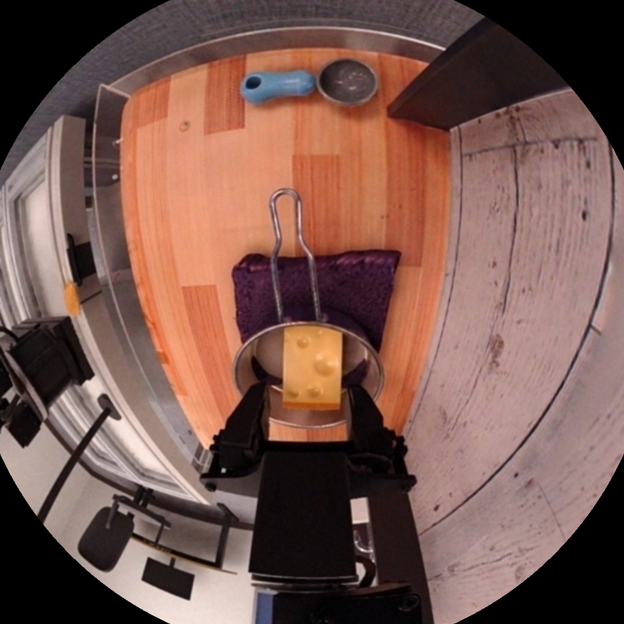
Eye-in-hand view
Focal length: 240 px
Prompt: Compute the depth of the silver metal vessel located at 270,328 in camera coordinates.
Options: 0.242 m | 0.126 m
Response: 0.126 m

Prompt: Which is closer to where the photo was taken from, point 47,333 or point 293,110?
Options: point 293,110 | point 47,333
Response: point 293,110

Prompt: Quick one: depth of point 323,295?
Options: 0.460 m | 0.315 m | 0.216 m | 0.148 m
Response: 0.148 m

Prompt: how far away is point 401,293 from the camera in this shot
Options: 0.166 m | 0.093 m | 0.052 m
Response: 0.166 m

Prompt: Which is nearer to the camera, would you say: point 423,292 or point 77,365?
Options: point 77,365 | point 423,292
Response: point 423,292

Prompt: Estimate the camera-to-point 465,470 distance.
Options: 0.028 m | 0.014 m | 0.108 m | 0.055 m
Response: 0.108 m

